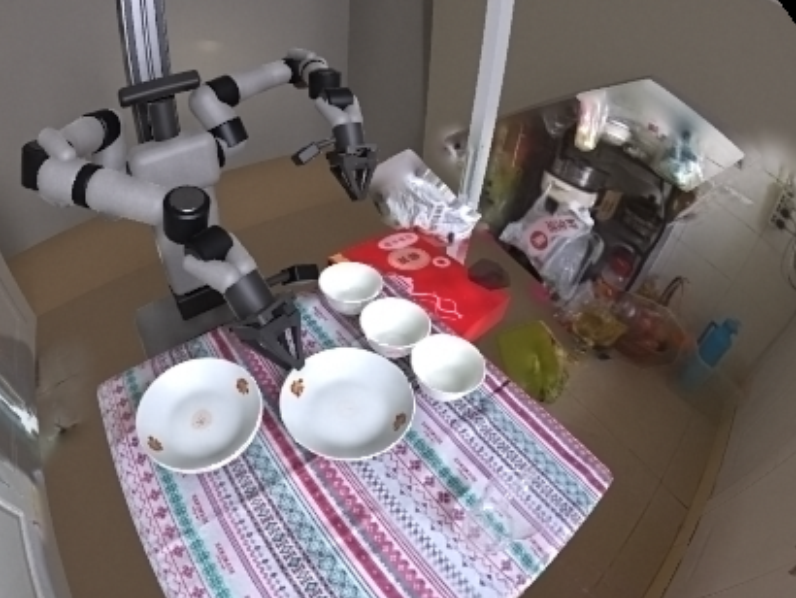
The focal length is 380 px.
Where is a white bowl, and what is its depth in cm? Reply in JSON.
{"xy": [449, 364], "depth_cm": 55.5}
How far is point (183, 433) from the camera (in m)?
0.465
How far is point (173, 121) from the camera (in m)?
0.658
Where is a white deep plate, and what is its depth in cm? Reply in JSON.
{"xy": [319, 404], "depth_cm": 51.2}
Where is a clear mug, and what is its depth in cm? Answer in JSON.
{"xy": [507, 515], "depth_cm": 39.0}
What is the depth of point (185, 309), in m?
1.102
